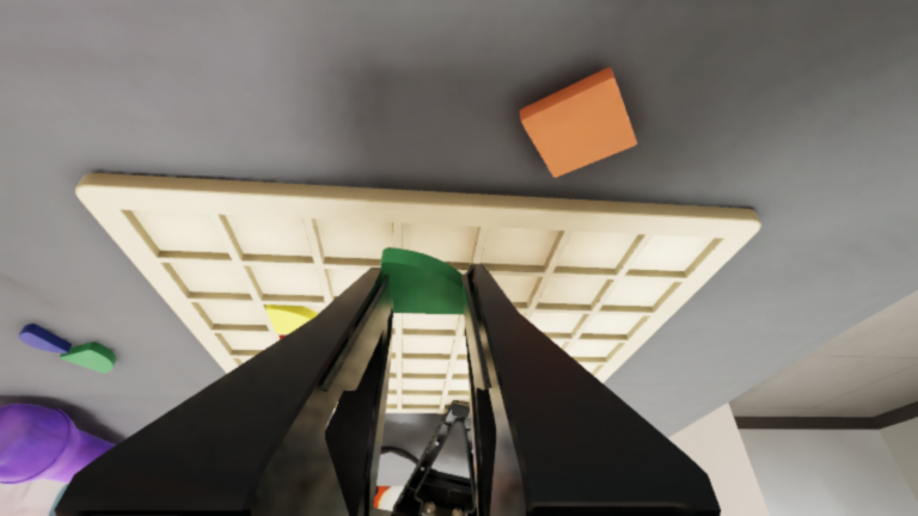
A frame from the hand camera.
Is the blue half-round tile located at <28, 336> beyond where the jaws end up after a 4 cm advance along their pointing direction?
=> Yes.
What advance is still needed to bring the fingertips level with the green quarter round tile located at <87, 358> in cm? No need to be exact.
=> 7 cm.
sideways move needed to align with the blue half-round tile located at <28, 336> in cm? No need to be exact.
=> 20 cm left.
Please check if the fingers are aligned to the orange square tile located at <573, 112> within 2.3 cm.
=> No.
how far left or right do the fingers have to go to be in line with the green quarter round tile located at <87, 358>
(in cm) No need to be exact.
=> 19 cm left.
